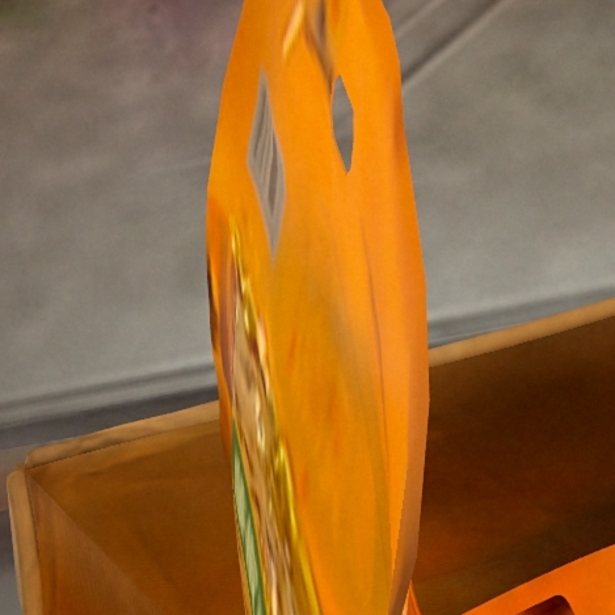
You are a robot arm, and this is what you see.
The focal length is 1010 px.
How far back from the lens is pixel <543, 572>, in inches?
18.5 inches
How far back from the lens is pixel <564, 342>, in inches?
12.6 inches
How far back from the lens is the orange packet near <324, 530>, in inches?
4.7 inches
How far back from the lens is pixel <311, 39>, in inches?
4.8 inches
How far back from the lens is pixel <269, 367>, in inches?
6.2 inches
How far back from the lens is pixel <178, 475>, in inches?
13.2 inches
